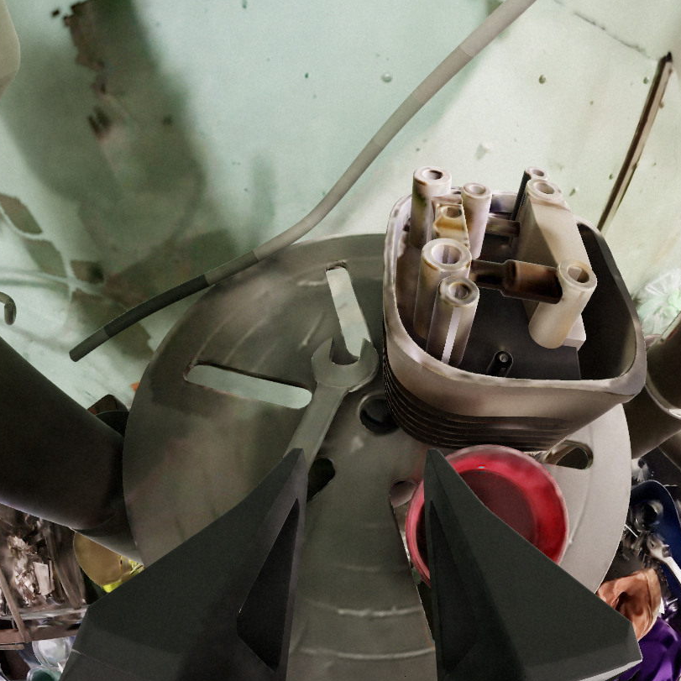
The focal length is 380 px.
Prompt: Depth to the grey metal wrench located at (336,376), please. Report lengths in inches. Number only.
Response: 7.3

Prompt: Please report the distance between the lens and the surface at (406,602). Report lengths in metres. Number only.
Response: 0.127

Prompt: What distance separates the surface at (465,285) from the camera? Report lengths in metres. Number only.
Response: 0.108

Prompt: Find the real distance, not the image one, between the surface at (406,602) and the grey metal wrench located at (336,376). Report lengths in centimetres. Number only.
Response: 11.1

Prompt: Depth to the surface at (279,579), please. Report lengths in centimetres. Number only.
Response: 8.4

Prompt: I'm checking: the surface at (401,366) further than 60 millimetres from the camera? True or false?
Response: true

